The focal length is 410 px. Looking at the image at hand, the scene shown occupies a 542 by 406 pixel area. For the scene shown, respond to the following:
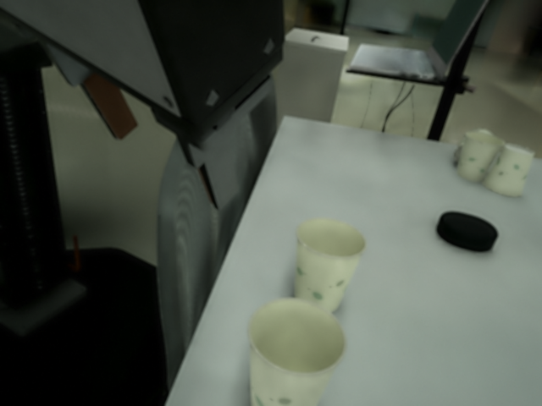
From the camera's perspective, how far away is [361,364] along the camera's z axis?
0.392 meters

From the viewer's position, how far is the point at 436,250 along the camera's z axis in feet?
1.918

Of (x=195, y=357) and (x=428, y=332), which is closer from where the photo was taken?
(x=195, y=357)

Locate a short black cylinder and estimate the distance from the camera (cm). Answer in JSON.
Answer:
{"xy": [467, 230], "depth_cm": 59.0}

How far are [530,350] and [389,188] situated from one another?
36.8cm

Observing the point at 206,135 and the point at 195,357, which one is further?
the point at 195,357

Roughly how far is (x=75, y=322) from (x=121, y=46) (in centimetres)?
95.3

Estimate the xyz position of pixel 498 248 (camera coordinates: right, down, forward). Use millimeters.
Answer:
(339, 68, 613)

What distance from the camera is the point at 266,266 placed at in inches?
19.85

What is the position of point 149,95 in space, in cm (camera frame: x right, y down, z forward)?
(-3.7, -3.3, 12.5)

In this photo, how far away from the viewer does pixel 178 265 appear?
1.236 feet

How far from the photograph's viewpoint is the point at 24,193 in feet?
2.654

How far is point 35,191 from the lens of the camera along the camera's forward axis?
86.6 centimetres

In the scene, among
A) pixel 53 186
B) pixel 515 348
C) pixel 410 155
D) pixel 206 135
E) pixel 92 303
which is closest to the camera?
pixel 206 135

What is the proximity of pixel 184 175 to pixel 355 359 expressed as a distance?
250mm

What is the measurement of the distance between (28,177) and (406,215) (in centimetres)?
74.0

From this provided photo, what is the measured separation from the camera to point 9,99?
28.61 inches

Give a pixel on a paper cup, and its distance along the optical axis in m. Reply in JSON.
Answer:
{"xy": [328, 254], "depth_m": 0.472}

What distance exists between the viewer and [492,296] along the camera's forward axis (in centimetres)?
50.9
